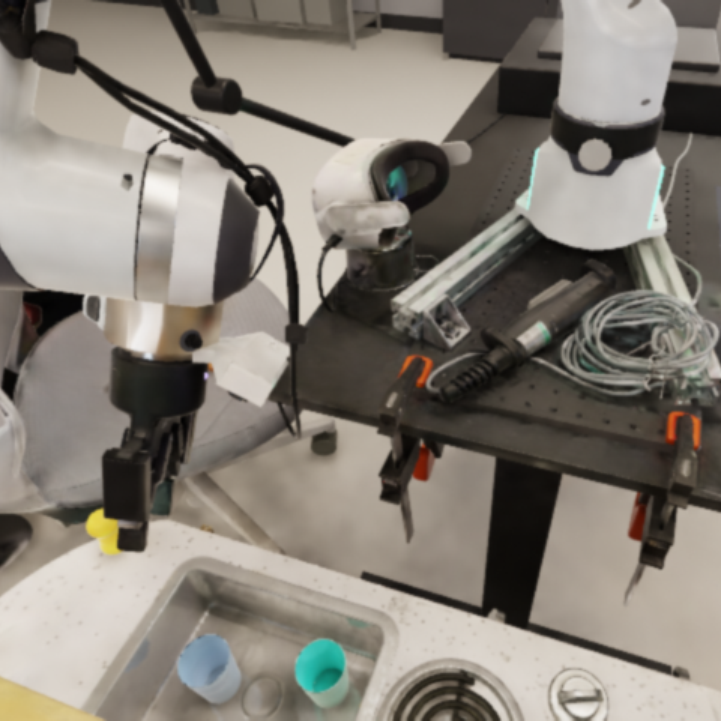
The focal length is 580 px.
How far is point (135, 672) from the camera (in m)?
0.562
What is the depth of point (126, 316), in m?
0.440
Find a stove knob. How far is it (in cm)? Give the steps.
Location: (577, 688)
Edge pixels: (568, 714), (590, 682)
Size in pixels = √((590 − 568)² + (714 − 682)²) = 39 px
True size ≈ 3.4 cm
Depth = focal length × true size / size in pixels = 580 × 3.4 / 39 = 50.6 cm
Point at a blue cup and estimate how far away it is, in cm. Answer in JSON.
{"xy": [217, 663], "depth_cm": 60.5}
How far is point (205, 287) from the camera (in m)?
0.371
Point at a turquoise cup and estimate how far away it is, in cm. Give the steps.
Location: (325, 657)
Edge pixels: (305, 692), (343, 653)
Size in pixels = √((343 − 305)² + (692 − 653)²) = 54 px
True size ≈ 5.1 cm
Depth = focal length × true size / size in pixels = 580 × 5.1 / 54 = 54.8 cm
